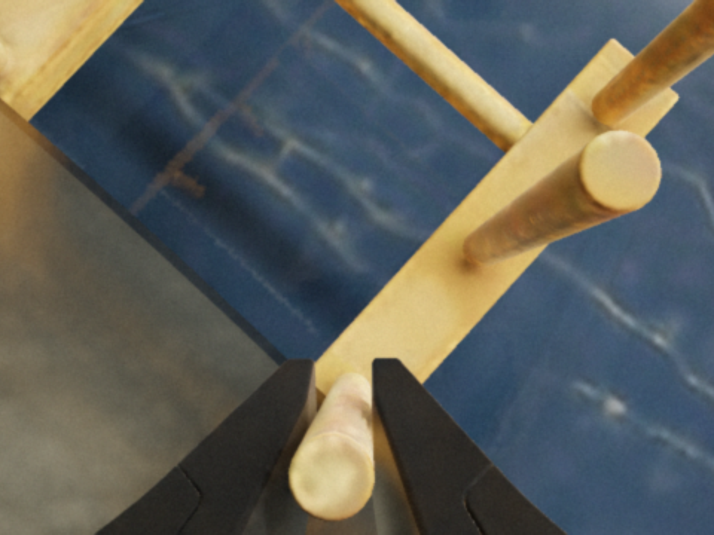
Q: Work out whether the surface at (548, 0) or the wooden rack @ (426, 320) is the more distant one.
A: The surface at (548, 0)
Q: Need the farther of the surface at (69, 257) and the surface at (58, 20) from the camera.
A: The surface at (58, 20)
Q: Please give distance of the wooden rack @ (426, 320) from the surface at (635, 299).
A: About 4.0 in
Q: What is the true 3D distance from the surface at (69, 257) to the surface at (284, 235)?
A: About 3.9 in
Q: What is the distance between the camera and the surface at (284, 235)?
A: About 9.3 in
Q: How far into the scene is the surface at (586, 342), counting from the camera?
A: About 9.2 in
